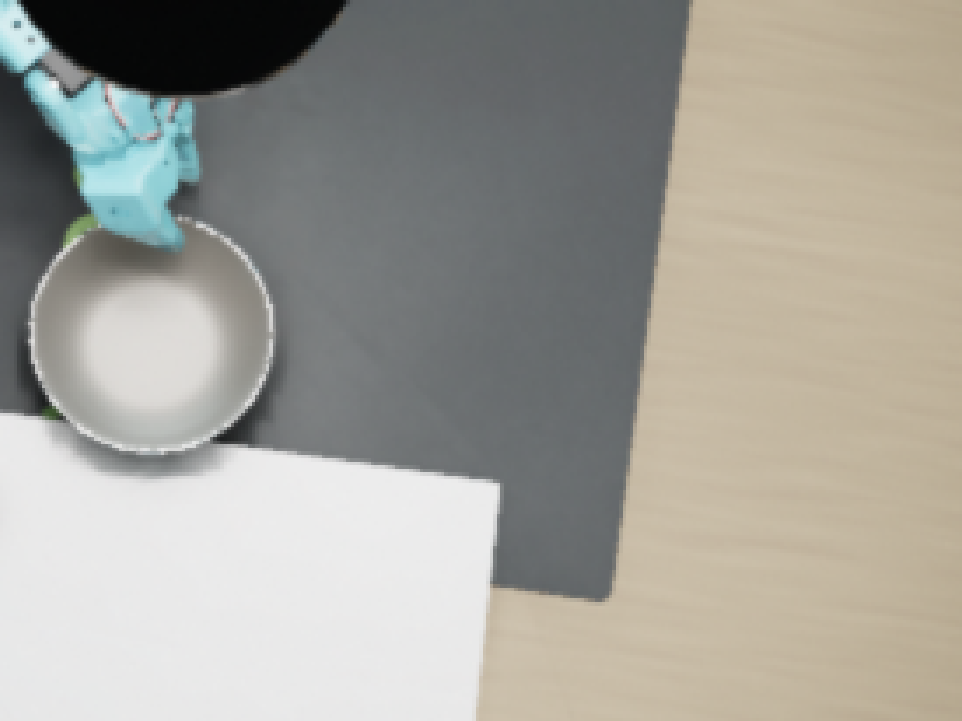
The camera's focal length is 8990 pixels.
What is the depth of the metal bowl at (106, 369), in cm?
447.7
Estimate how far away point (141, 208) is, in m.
4.381
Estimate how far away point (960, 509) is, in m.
4.526
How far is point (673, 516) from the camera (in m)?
4.519
